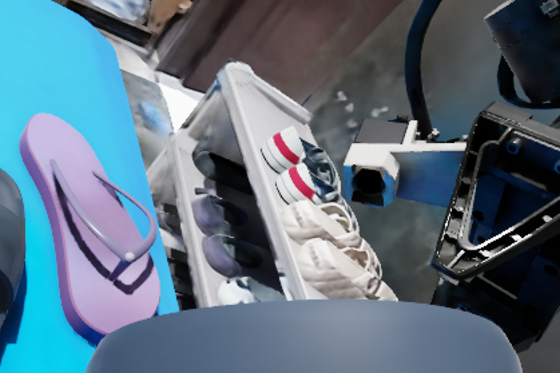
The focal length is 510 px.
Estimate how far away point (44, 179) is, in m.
0.46
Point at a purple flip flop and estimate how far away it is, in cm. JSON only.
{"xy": [96, 254], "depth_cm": 44.7}
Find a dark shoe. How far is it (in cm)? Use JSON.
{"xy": [205, 166], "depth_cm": 117.0}
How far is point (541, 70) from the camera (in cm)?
28.0
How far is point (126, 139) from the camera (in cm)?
61.5
